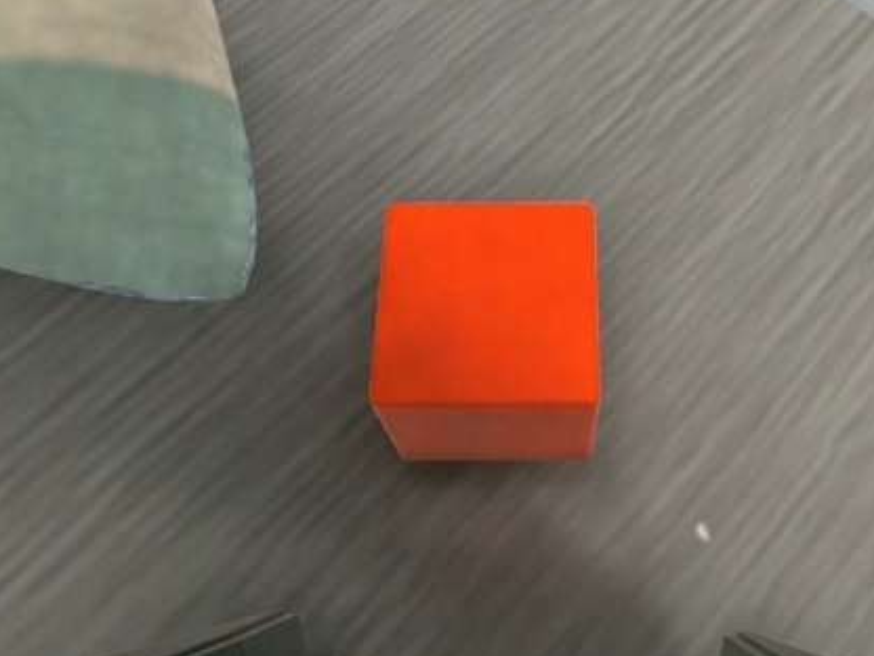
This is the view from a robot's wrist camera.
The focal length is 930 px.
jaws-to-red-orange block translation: 1 mm right; 28 mm up; 24 mm forward
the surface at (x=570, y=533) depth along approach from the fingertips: 21 mm
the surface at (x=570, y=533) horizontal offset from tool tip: 8 mm right
